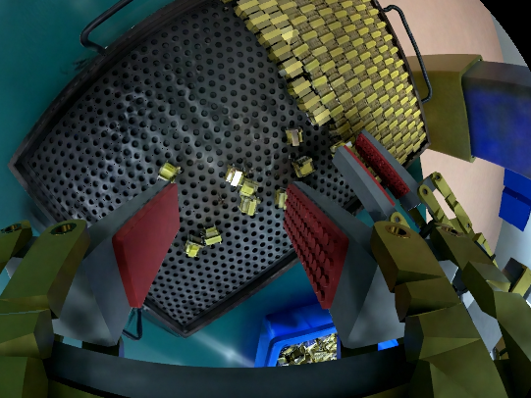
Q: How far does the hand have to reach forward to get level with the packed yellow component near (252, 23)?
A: The packed yellow component near (252, 23): 3.4 in.
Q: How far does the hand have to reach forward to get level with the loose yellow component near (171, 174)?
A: The loose yellow component near (171, 174): 3.0 in.
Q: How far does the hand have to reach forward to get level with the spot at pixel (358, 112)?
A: The spot at pixel (358, 112): 4.6 in.
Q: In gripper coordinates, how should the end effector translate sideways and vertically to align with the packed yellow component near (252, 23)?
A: It's 0.6 in right and 5.1 in up in the gripper's frame.
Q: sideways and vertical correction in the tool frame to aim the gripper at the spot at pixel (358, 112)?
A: To center the spot at pixel (358, 112) on the tool axis, the gripper moves 4.9 in right and 2.5 in up.
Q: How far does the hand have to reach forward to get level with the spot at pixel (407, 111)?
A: The spot at pixel (407, 111): 5.2 in.
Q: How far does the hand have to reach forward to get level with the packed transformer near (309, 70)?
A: The packed transformer near (309, 70): 4.0 in.
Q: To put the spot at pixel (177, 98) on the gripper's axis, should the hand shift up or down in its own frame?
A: For pointing at the spot at pixel (177, 98), the required vertical shift in gripper coordinates is up.
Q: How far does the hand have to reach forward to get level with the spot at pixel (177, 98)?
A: The spot at pixel (177, 98): 3.6 in.
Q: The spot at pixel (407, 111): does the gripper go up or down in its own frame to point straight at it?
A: In the gripper's own frame, the vertical direction toward the spot at pixel (407, 111) is up.
